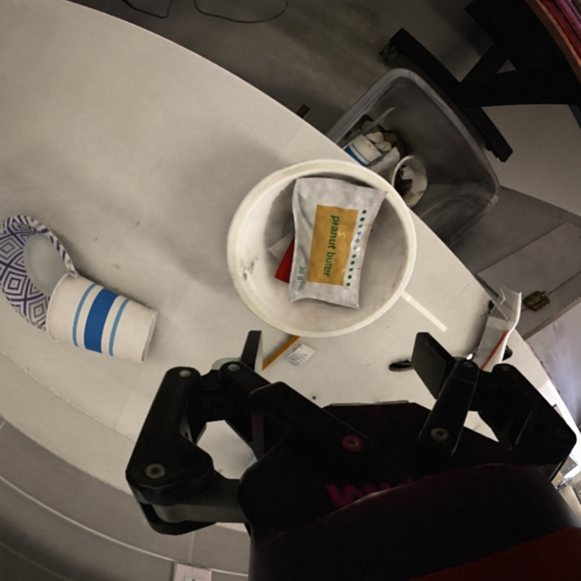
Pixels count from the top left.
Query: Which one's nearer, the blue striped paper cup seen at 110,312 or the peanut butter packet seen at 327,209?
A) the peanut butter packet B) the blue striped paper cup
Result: A)
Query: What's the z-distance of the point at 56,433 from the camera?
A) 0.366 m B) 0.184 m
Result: A)
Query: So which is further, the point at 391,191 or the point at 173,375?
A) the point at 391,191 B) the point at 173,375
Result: A)
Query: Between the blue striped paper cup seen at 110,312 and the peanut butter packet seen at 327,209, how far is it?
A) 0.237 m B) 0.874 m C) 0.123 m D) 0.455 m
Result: A)
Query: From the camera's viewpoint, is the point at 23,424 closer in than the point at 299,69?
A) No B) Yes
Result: B)
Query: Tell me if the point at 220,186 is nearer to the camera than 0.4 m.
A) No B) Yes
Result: B)
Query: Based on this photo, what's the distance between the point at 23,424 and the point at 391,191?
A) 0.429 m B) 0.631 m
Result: B)
